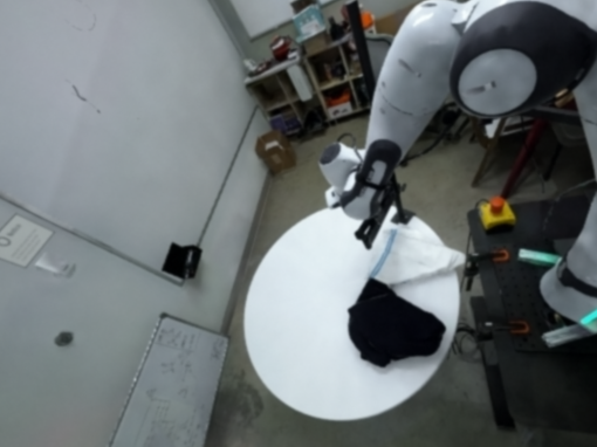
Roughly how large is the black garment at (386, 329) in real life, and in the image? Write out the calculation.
True size: about 28.3 cm
Endpoints: (350, 306), (428, 356)
Size in pixels = sqrt((428 - 350)^2 + (356 - 306)^2) = 93 px
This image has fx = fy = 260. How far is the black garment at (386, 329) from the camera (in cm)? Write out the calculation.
Depth = focal length * true size / size in pixels = 260 * 28.3 / 93 = 79.1 cm
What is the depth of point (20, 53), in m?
1.123
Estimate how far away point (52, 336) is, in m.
1.101
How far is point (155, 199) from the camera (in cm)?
160.1
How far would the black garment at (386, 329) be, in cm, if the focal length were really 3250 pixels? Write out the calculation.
Depth = focal length * true size / size in pixels = 3250 * 28.3 / 93 = 989.0 cm
